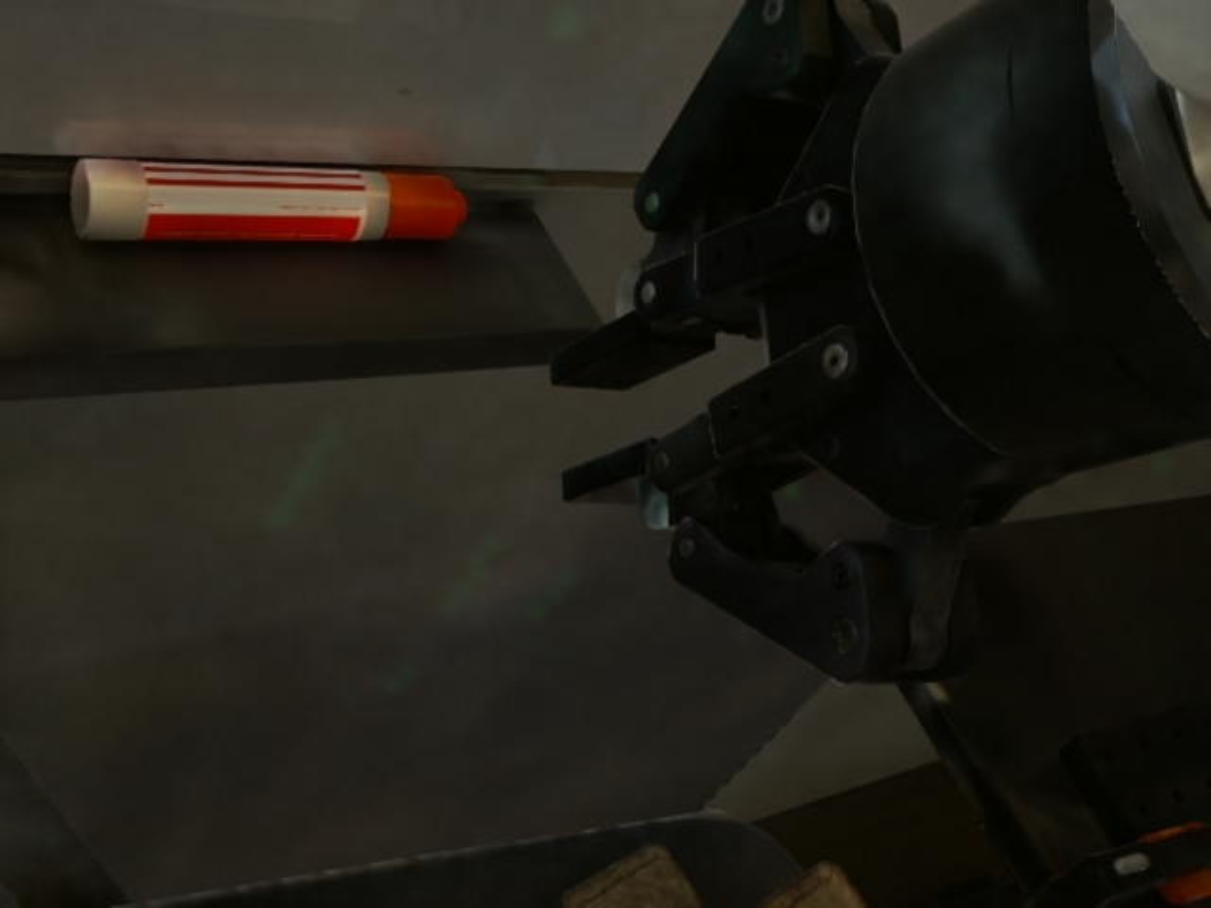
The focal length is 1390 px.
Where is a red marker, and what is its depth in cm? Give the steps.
Pixel: (157, 199)
Edge pixels: (70, 199), (389, 199)
Size in pixels = 389 - 70 = 319 px
Real size ≈ 9.8 cm
Depth = focal length × real size / size in pixels = 1390 × 9.8 / 319 = 42.7 cm
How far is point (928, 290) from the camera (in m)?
0.197
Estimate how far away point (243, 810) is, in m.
0.863
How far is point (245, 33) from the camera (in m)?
0.404
